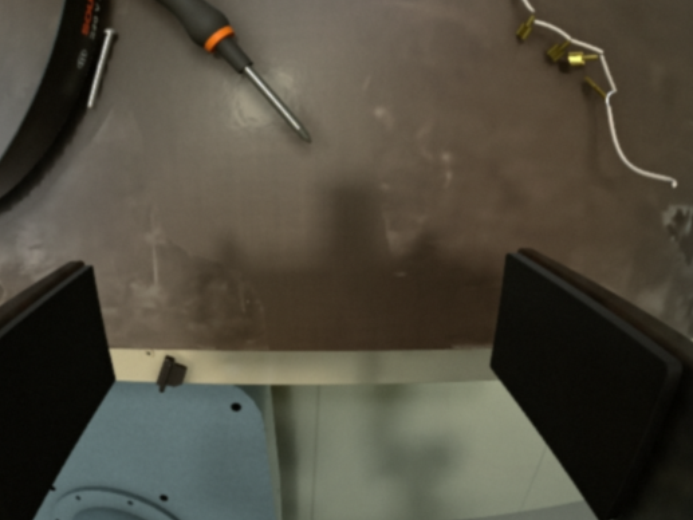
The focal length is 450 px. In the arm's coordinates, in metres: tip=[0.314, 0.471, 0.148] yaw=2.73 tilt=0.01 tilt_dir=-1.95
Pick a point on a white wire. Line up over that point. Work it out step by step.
White wire: pixel (523, 34)
Going straight down, the gripper lands at: (297, 214)
Error right in the image ≈ 0.118 m
Error up in the image ≈ 0.098 m
Image right, in the arm's axes = (cos(yaw), sin(yaw)) = (cos(2.73), sin(2.73)) = (-0.916, 0.400)
Image up, in the arm's axes = (-sin(yaw), cos(yaw)) = (-0.400, -0.916)
Move = error right × image right + error up × image up = 0.118 × (-0.916, 0.400) + 0.098 × (-0.400, -0.916) = (-0.147, -0.043) m
New position = tip + move = (0.314, 0.471) + (-0.147, -0.043) = (0.167, 0.428) m
Distance to move = √((-0.147)² + (-0.043)²) = 0.153 m
Lined up before moving (within 0.02 m)? 0.153 ≥ 0.02, so no
